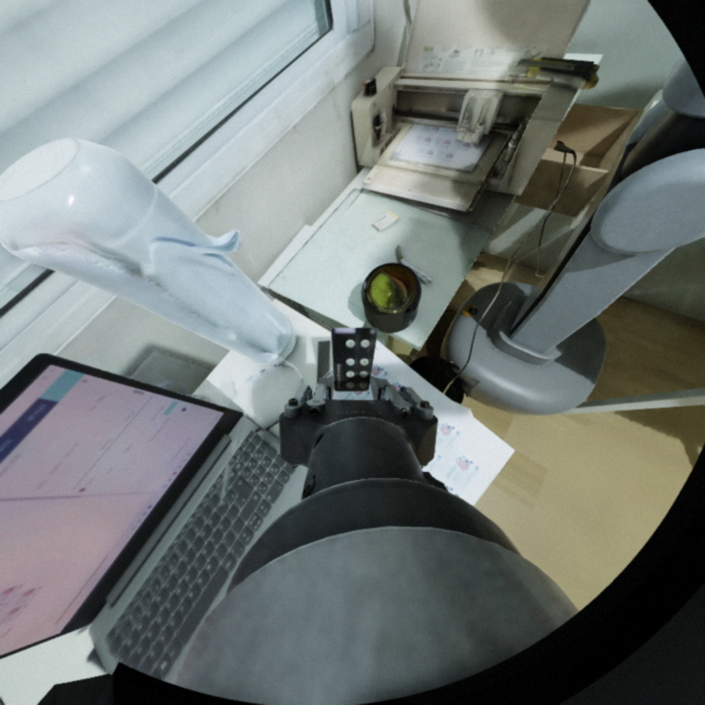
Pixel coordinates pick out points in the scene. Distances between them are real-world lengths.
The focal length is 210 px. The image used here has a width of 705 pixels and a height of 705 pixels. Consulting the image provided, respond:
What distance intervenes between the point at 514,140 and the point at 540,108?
4.6 centimetres

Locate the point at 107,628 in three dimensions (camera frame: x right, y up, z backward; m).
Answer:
(-0.355, -0.401, -0.303)

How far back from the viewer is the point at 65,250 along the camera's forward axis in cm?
14.9

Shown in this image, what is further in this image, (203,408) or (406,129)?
(406,129)

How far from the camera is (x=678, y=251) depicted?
75.6 cm

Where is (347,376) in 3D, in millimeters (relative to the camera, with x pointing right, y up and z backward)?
(-6, -28, -236)

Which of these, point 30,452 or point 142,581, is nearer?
point 30,452

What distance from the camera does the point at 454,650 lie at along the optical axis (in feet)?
0.067

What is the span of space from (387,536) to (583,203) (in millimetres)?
1007

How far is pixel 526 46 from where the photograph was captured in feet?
1.381

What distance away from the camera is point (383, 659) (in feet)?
0.065

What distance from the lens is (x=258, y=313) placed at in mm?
309

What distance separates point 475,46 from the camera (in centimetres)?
45.2

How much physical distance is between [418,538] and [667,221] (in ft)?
1.958

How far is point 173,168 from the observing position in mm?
339

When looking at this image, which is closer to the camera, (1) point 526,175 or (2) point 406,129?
(1) point 526,175

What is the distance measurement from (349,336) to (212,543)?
1.277 ft
